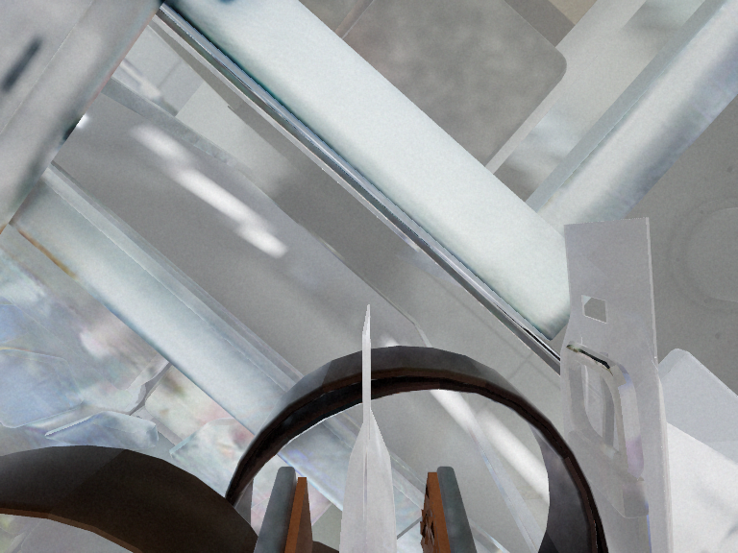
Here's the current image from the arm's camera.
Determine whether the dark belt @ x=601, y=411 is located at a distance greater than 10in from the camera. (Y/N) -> N
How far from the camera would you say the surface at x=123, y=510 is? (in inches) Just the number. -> 4.4
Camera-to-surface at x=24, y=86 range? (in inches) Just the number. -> 4.9
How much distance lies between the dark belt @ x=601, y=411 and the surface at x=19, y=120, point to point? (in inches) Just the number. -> 8.5
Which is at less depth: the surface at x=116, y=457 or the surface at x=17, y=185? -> surface at x=116, y=457
